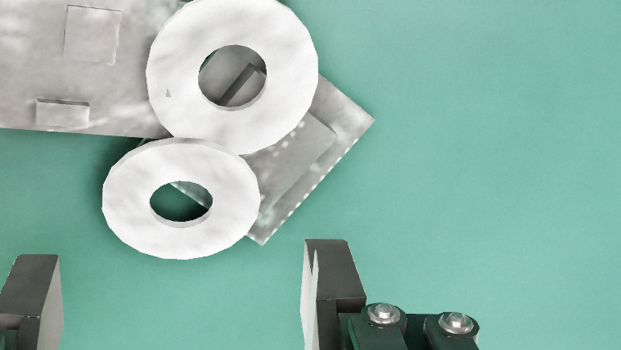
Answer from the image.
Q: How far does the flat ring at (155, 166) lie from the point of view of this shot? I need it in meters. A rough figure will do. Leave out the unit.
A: 0.18
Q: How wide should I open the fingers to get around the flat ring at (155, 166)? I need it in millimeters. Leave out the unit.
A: 33
